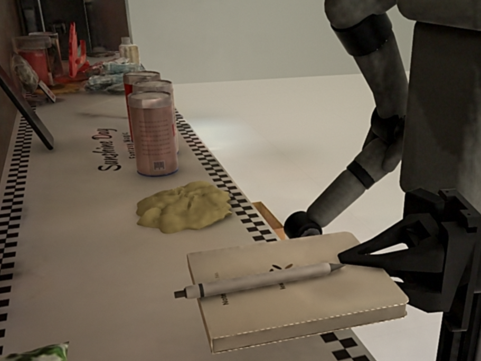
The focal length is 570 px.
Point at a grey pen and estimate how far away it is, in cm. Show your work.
Position in the image: (210, 289)
Opposite edges: (174, 295), (344, 264)
Apparent span = sqrt((344 - 174)^2 + (295 - 264)^2) = 173 px
True span: about 12.8 cm
Distance = focal length * true span / apparent span = 570 * 12.8 / 173 = 42.2 cm
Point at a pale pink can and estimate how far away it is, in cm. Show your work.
Position in the image: (156, 161)
Opposite edges: (150, 108), (157, 176)
Apparent span = sqrt((157 - 150)^2 + (176 - 108)^2) = 68 px
True span: about 10.5 cm
Distance = focal length * true span / apparent span = 570 * 10.5 / 68 = 88.0 cm
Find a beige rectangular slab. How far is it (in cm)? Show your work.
Position in the image: (320, 314)
Opposite edges: (203, 323), (398, 286)
Apparent span = sqrt((398 - 203)^2 + (323 - 286)^2) = 198 px
True span: about 14.1 cm
Distance = focal length * true span / apparent span = 570 * 14.1 / 198 = 40.6 cm
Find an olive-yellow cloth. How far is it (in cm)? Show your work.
Position in the image: (192, 211)
Opposite edges: (136, 223), (228, 195)
Apparent span = sqrt((228 - 136)^2 + (223 - 195)^2) = 96 px
True span: about 13.5 cm
Distance = focal length * true span / apparent span = 570 * 13.5 / 96 = 80.2 cm
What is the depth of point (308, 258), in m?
0.451
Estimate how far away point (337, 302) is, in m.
0.396
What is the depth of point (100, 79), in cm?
140.4
